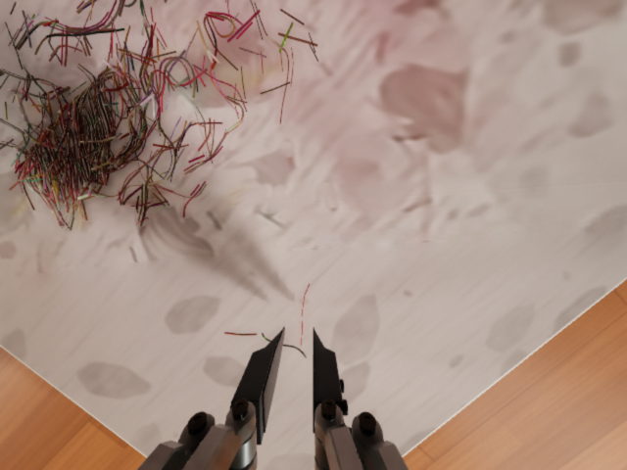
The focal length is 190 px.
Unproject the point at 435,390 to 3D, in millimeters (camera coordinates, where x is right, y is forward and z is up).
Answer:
(103, 158, -131)

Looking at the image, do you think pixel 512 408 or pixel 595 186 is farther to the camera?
pixel 512 408

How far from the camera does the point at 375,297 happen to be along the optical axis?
0.487ft

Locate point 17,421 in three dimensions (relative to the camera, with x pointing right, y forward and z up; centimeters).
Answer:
(-81.3, 51.6, -51.2)

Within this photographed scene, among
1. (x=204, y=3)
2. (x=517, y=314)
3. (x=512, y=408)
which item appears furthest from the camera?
(x=512, y=408)

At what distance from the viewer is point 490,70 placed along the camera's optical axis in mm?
128

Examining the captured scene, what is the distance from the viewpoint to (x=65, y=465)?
0.533 metres

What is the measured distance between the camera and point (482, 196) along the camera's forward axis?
0.139 metres

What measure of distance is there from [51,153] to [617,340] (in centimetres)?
107.3

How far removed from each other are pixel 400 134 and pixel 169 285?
0.207 metres

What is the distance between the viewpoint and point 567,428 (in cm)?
51.1

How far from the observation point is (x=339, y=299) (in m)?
0.149

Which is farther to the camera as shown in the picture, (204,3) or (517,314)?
(517,314)

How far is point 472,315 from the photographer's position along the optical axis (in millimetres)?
150

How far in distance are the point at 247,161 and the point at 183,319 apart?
0.135m

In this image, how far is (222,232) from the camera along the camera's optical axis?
0.143 m

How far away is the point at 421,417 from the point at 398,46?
288mm
